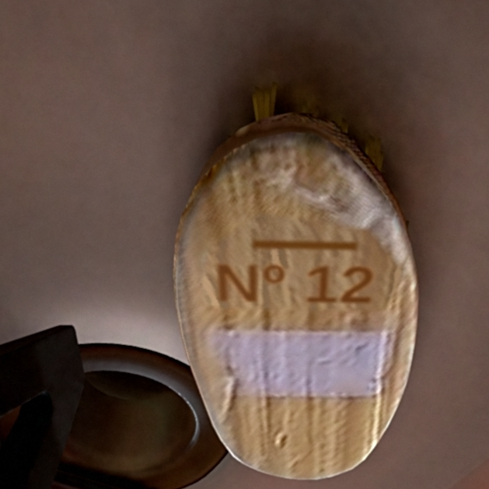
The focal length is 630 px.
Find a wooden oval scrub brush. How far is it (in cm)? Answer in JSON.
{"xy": [271, 223], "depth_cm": 14.1}
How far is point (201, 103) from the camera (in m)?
0.153
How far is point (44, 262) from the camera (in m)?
0.182
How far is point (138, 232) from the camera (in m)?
0.177
